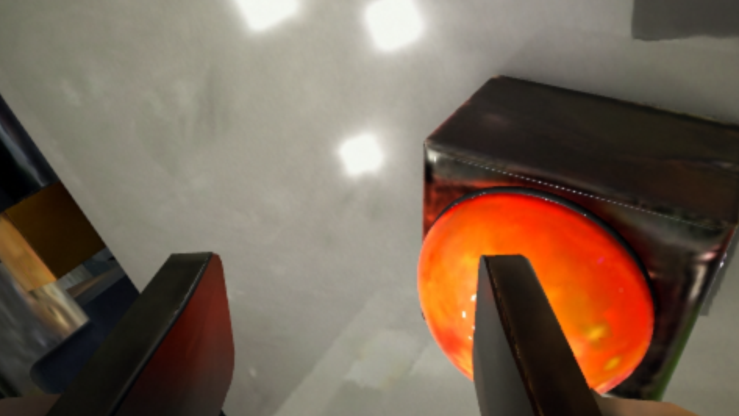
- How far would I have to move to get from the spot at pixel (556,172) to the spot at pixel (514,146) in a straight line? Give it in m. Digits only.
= 0.022
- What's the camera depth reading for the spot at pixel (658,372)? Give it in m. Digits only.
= 0.210
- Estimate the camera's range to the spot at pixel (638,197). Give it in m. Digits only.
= 0.181
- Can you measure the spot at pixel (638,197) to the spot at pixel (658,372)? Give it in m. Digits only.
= 0.074
